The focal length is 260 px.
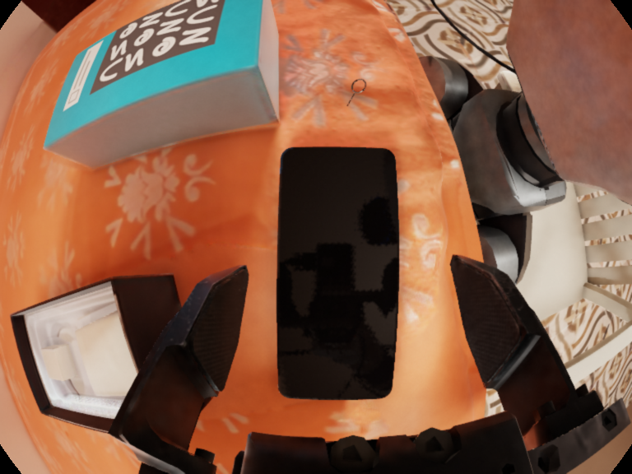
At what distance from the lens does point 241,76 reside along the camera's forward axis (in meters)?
0.111

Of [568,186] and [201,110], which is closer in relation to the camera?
[201,110]

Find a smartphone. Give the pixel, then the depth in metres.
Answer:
(355, 322), 0.145 metres

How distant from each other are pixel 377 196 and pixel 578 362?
17.94 inches

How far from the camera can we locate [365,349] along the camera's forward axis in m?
0.143

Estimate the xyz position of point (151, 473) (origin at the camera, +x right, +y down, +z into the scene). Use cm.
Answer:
(-4.3, 6.2, 3.8)

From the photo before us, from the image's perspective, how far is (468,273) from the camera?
0.082 m

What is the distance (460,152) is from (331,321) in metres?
0.228

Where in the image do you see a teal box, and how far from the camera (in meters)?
(164, 58), 0.110 meters

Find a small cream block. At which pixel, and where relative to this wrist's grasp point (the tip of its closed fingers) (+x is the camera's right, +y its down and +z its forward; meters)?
(60, 359), offset (-0.221, 0.087, 0.017)

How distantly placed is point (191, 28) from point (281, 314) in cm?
18.7

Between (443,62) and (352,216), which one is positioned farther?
(443,62)

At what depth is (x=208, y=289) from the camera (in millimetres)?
73

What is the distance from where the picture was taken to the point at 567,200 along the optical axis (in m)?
0.458

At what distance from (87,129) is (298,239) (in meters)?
0.164

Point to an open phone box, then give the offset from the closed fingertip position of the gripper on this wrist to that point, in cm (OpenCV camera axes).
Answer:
(137, 309), offset (-11.1, 2.7, 1.2)

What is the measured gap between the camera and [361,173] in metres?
0.152

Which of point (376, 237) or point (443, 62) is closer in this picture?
point (376, 237)

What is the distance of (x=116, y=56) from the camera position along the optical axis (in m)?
0.115

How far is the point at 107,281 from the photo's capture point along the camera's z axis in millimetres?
103

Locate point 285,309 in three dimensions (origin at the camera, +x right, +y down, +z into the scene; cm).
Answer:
(-1.8, 4.2, 14.7)
